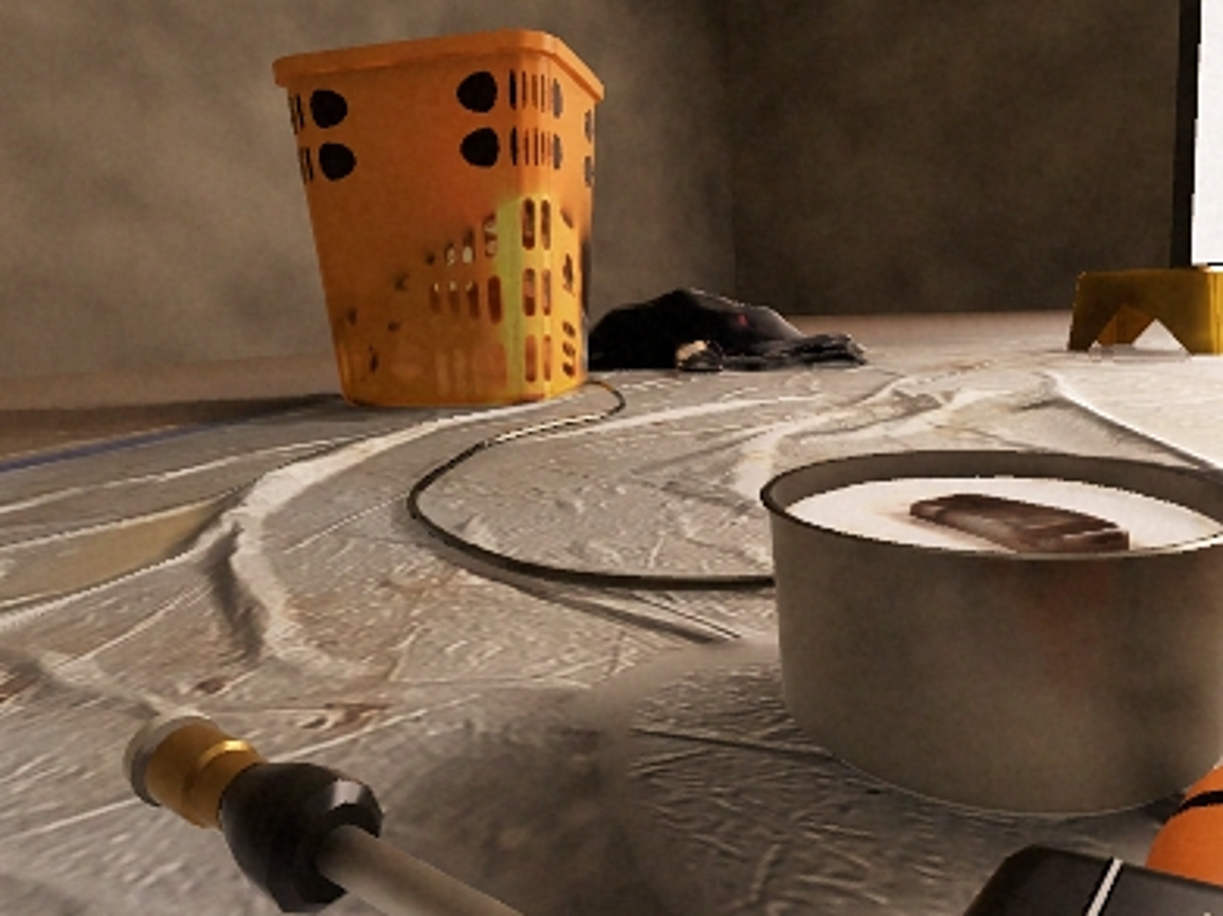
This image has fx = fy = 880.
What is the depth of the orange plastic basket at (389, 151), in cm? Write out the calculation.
Physical size ≈ 42.1 cm
Opposite edges: (433, 38), (476, 406)
Size in the image = √((476 − 433)² + (406 − 38)²) = 371 px
Depth = focal length × physical size / size in the image = 880 × 42.1 / 371 = 99.9 cm
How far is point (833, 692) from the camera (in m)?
0.224
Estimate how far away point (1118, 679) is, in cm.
19.4
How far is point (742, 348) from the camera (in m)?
1.488
